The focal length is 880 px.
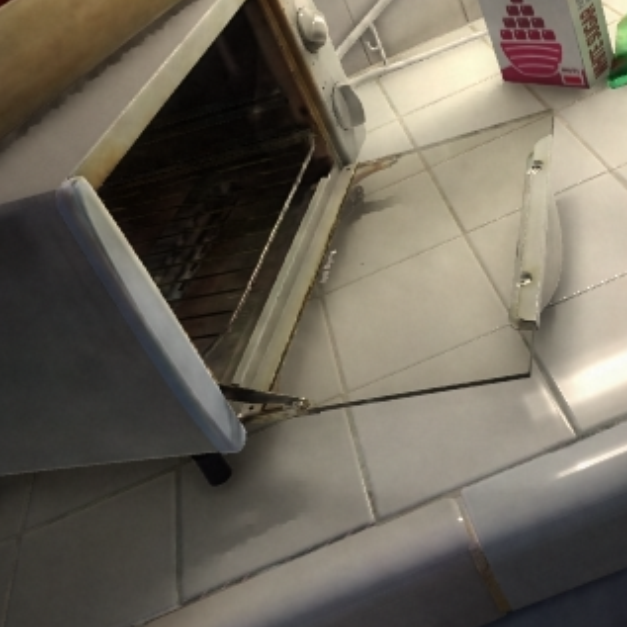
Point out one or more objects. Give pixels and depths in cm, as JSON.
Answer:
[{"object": "toaster oven", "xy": [82, 281], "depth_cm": 43.2}, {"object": "white clothes hanger", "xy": [366, 22], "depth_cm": 87.2}]

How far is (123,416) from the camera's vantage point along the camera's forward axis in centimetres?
49.6

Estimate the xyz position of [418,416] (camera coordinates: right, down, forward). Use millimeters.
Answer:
(60, 58, 502)

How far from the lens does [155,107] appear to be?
0.488 m

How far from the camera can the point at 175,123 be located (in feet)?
2.340

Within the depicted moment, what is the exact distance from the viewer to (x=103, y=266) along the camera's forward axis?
1.382 ft

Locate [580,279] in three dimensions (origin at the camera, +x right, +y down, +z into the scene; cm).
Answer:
(16.4, -2.1, 53.2)

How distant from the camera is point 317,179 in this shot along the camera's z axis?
71.6cm

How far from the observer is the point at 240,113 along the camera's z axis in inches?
27.06

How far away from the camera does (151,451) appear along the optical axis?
0.517m

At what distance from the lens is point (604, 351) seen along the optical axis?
0.480 m
